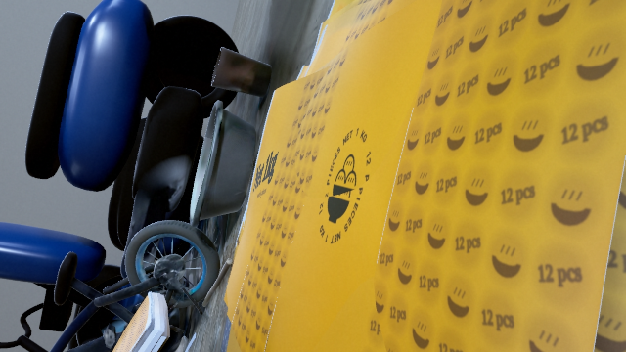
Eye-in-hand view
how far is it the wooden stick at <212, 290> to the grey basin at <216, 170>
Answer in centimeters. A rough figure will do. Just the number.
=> 47
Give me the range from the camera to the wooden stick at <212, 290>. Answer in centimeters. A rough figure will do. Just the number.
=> 154
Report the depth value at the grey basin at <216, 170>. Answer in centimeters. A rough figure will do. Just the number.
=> 130
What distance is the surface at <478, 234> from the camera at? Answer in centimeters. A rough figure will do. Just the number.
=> 24
